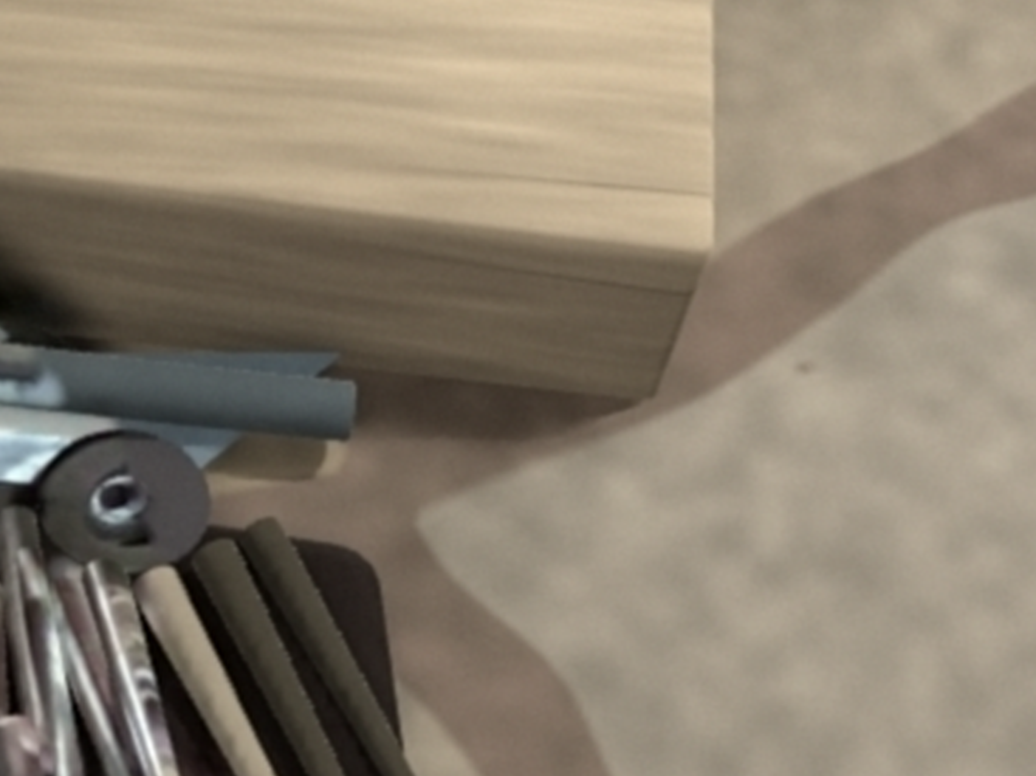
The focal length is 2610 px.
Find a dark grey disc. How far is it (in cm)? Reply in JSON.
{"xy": [117, 514], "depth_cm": 134.1}
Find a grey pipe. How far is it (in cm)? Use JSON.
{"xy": [196, 399], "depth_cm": 136.0}
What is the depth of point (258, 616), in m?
1.302
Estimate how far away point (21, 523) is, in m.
1.316
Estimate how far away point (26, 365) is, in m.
1.352
